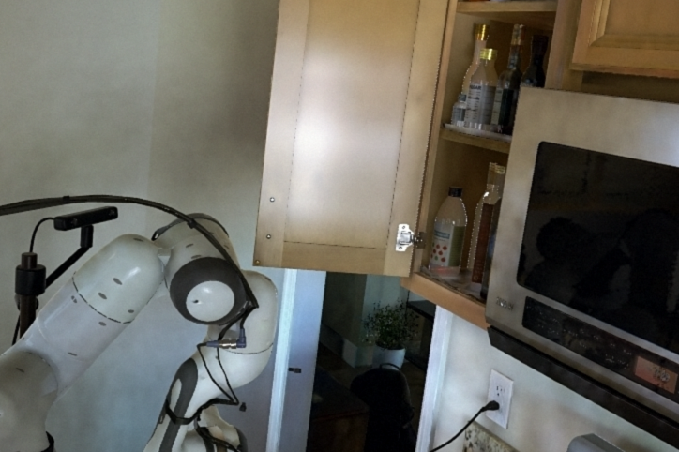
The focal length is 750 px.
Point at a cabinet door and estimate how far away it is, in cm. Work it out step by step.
Location: (387, 10)
Edges: (269, 98), (431, 115)
Span in the image = sqrt((431 - 269)^2 + (115 - 98)^2) = 163 px
Real span ≈ 32.5 cm
Depth = focal length * real span / span in the image = 750 * 32.5 / 163 = 149.5 cm
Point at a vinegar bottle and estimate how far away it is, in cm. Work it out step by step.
Location: (452, 210)
Edges: (443, 275), (454, 196)
Span in the image = sqrt((454 - 443)^2 + (275 - 196)^2) = 80 px
Real span ≈ 16.8 cm
Depth = focal length * real span / span in the image = 750 * 16.8 / 80 = 157.5 cm
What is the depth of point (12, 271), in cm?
228.8
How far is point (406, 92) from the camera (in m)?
1.50
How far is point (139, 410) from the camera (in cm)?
261.1
